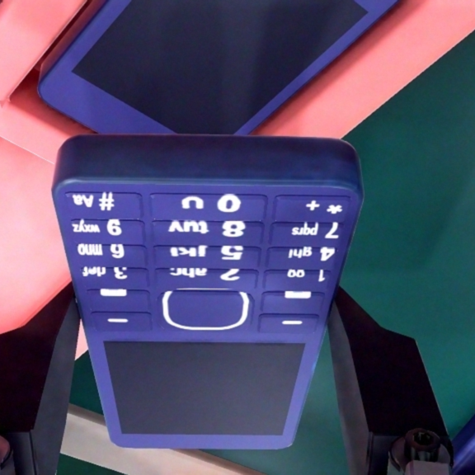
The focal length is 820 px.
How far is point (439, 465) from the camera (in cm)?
11.2
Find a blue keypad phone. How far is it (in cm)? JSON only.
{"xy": [190, 306], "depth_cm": 17.3}
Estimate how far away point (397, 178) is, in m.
0.28
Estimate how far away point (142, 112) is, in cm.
21.9
